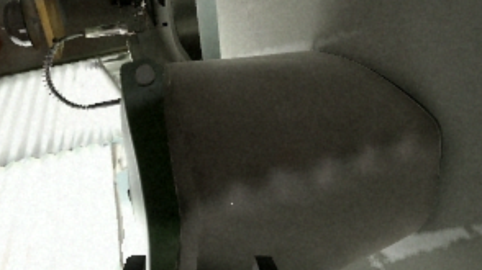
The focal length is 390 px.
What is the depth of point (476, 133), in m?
0.25
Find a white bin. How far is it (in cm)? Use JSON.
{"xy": [209, 162], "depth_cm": 23.8}
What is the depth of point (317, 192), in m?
0.24
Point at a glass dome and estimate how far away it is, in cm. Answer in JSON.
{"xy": [13, 4], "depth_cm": 185.4}
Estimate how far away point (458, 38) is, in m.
0.25
